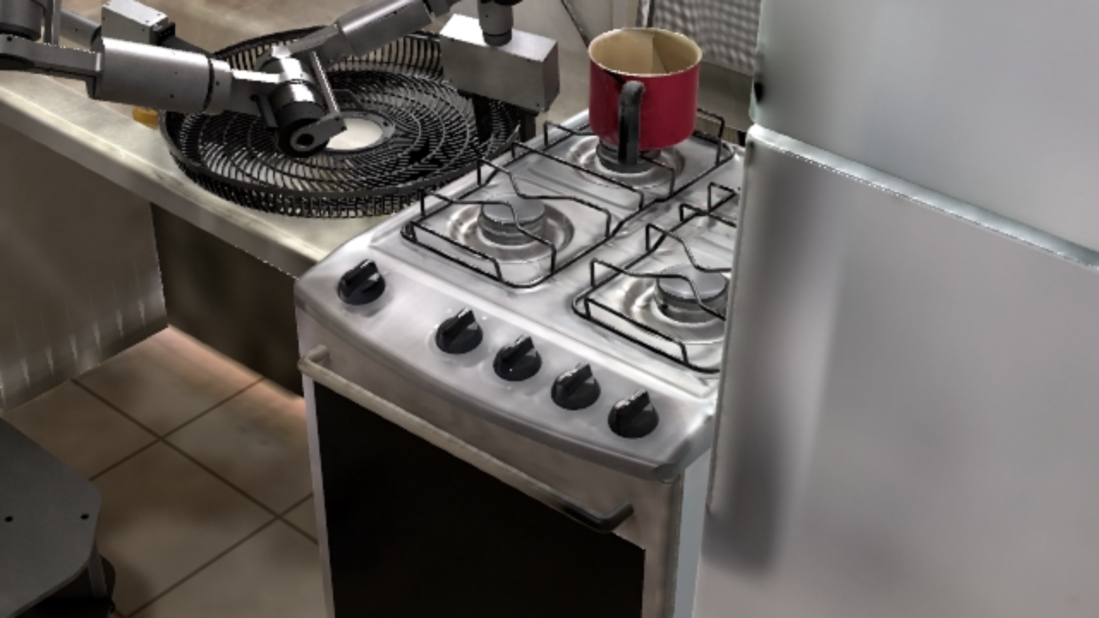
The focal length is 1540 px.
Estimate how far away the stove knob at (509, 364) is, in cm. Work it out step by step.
True size: about 4.7 cm
Edges: (494, 372), (537, 351)
Size in the image = sqrt((537 - 494)^2 + (372 - 351)^2) = 48 px
Depth = focal length * true size / size in the image = 1540 * 4.7 / 48 = 150.8 cm
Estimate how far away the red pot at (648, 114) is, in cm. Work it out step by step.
True size: about 12.7 cm
Edges: (589, 96), (696, 96)
Size in the image = 696 - 589 = 107 px
Depth = focal length * true size / size in the image = 1540 * 12.7 / 107 = 182.8 cm
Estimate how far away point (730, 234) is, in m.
1.75
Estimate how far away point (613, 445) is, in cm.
144.7
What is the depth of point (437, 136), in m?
2.12
